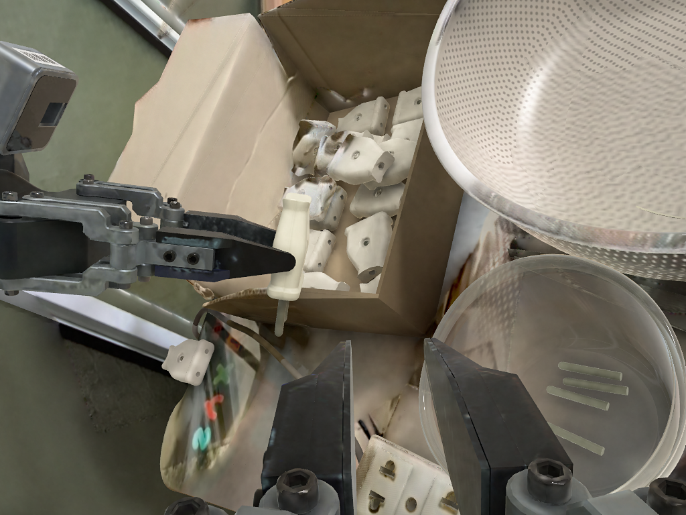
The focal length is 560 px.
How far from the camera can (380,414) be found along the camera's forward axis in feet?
1.13

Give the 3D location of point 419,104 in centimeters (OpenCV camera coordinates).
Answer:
(5.9, -11.8, 43.0)

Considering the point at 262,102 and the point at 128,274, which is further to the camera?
the point at 262,102

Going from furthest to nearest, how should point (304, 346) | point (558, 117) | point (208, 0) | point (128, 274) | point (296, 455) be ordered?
1. point (208, 0)
2. point (304, 346)
3. point (558, 117)
4. point (128, 274)
5. point (296, 455)

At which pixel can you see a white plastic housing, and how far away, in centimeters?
[291, 222], 25.4 centimeters

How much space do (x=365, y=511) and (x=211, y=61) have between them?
0.36m

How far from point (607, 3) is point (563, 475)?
1.275 ft

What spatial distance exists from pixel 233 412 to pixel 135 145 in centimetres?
23.2

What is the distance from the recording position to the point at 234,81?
44.6 cm

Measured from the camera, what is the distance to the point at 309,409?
0.09 meters

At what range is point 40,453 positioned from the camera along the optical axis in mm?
533

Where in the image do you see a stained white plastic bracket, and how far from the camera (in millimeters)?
(351,155), 400 millimeters

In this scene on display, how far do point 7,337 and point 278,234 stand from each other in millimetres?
437

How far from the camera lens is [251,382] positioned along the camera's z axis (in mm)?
424

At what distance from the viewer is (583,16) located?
0.37m

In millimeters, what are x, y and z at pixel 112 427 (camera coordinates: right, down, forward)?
(-252, 186, 610)

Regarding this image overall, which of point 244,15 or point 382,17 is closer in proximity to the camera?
point 382,17

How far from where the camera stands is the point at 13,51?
22.7 cm

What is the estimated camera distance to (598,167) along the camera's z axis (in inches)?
12.67
